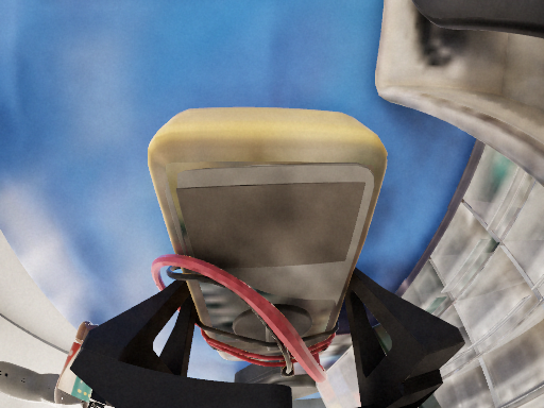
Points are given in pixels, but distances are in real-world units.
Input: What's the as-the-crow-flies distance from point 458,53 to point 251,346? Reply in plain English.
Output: The 3D distance between point 458,53 and point 251,346 comes to 9 in.
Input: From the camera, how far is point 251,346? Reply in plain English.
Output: Point 251,346 is at a depth of 5 in.
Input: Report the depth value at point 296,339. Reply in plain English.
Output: The range from the camera to point 296,339 is 3 in.
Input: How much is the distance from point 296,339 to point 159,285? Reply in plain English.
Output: The segment joining point 296,339 and point 159,285 has a length of 3 in.
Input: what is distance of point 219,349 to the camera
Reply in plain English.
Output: From the lens, point 219,349 is about 5 in away.
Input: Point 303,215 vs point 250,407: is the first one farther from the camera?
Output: yes
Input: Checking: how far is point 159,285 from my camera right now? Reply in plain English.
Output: The distance between the lens and point 159,285 is 5 in.
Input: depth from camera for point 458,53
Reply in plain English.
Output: The distance from the camera to point 458,53 is 4 in.
